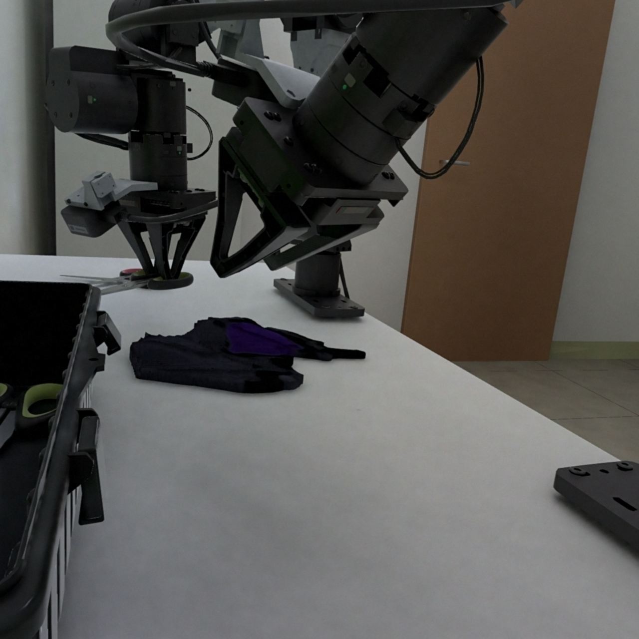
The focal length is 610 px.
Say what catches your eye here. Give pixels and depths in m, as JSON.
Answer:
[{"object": "green handled scissors", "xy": [156, 281], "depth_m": 0.622}]

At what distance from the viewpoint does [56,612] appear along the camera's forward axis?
22.1cm

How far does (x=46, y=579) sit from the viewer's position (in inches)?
5.88

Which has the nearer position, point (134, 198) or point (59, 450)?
point (59, 450)

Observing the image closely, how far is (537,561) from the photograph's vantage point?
30.8 cm

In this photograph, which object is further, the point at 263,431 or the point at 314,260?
the point at 314,260

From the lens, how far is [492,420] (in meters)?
0.490

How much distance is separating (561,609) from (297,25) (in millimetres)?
696

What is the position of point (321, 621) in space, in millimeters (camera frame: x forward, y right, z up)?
(254, 1, -126)

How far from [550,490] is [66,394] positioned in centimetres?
29.3

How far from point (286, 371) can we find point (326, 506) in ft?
0.681

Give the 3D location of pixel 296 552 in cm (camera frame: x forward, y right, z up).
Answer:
(29.8, -1.1, -11.4)

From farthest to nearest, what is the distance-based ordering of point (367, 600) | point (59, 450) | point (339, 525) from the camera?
point (339, 525)
point (367, 600)
point (59, 450)

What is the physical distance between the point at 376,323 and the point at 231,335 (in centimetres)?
24.3

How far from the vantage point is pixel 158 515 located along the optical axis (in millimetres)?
318

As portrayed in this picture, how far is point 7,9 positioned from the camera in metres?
1.594

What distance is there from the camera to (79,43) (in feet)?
6.098

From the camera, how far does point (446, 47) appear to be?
0.279 metres
